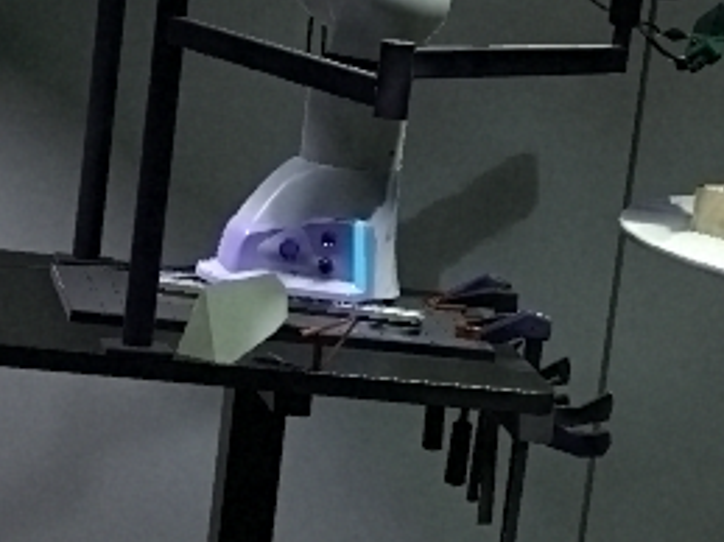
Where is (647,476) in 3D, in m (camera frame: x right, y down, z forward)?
(0.384, 0.277, 5.234)

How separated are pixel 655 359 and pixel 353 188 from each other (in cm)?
106.5

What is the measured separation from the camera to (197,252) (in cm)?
519.0

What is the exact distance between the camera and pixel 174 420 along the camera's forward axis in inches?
205.72

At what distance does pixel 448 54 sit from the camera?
362.9cm

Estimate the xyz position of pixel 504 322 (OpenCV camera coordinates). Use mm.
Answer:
(154, 56, 4214)

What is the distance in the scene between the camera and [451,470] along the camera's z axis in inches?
167.74

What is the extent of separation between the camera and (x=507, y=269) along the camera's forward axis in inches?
204.38

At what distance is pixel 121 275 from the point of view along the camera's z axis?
4398 millimetres

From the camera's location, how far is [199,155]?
5170 millimetres

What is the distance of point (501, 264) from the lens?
204.34 inches

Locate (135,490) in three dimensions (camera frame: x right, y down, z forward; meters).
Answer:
(-0.304, 0.295, 5.240)

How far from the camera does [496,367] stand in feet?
13.655
